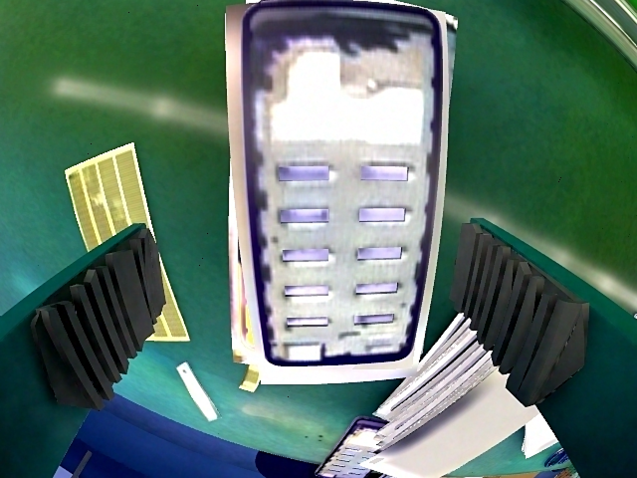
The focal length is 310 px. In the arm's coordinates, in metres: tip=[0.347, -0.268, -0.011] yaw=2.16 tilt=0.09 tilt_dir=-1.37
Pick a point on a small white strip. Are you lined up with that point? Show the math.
Small white strip: at (191, 383)
Where the gripper would land: (317, 217)
Error right in the image ≈ -0.153 m
Error up in the image ≈ -0.229 m
Image right, in the arm's axes = (cos(yaw), sin(yaw)) = (cos(2.16), sin(2.16)) = (-0.556, 0.831)
Image up, in the arm's axes = (-sin(yaw), cos(yaw)) = (-0.831, -0.556)
Move = error right * image right + error up * image up = -0.153 * (-0.556, 0.831) + (-0.229) * (-0.831, -0.556) = (0.275, 0.000) m
Goal = tip + move = (0.347, -0.268) + (0.275, 0.000) = (0.622, -0.268) m
Distance to move = sqrt(0.275^2 + 0.000^2) = 0.275 m
Lined up (within 0.02 m)? 0.275 >= 0.02, so no
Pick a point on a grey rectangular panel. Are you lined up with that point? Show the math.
Grey rectangular panel: at (324, 278)
Where the gripper would land: (317, 217)
Error right in the image ≈ 0.003 m
Error up in the image ≈ -0.026 m
Image right, in the arm's axes = (cos(yaw), sin(yaw)) = (cos(2.16), sin(2.16)) = (-0.556, 0.831)
Image up, in the arm's axes = (-sin(yaw), cos(yaw)) = (-0.831, -0.556)
Move = error right * image right + error up * image up = 0.003 * (-0.556, 0.831) + (-0.026) * (-0.831, -0.556) = (0.020, 0.017) m
Goal = tip + move = (0.347, -0.268) + (0.020, 0.017) = (0.367, -0.251) m
Distance to move = sqrt(0.020^2 + 0.017^2) = 0.026 m
Lined up (within 0.02 m)? 0.026 >= 0.02, so no
